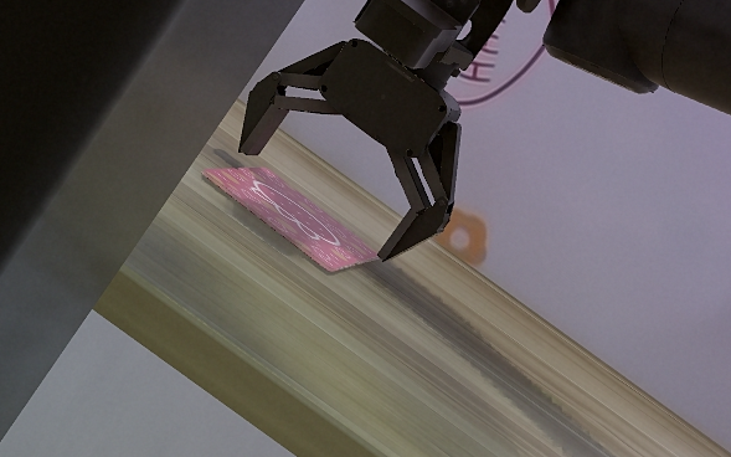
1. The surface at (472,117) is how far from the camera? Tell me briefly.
Somewhere near 1.28 meters.
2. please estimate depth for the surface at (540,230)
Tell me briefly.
I'd say 1.29 meters.
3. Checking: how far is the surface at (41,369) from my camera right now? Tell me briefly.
Its depth is about 0.57 meters.
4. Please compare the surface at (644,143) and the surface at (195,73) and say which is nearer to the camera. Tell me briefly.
Closer: the surface at (195,73)
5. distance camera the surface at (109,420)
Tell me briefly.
That's 1.37 meters.
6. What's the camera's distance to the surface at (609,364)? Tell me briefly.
About 1.31 meters.
